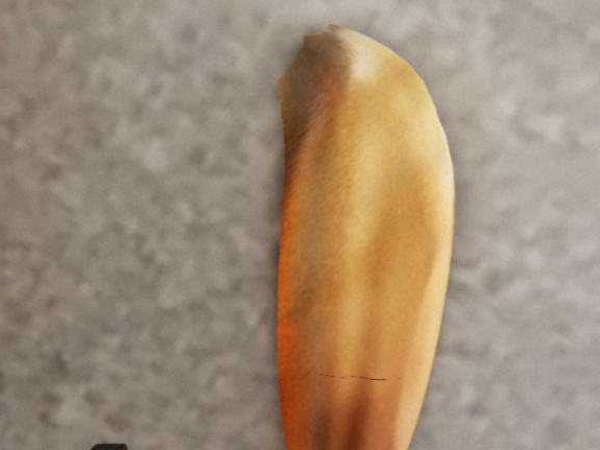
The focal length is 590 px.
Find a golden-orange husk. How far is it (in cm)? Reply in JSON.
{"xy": [363, 93], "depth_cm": 25.1}
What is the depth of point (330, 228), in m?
0.26
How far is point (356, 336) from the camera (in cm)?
27.1
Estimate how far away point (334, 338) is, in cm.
27.1
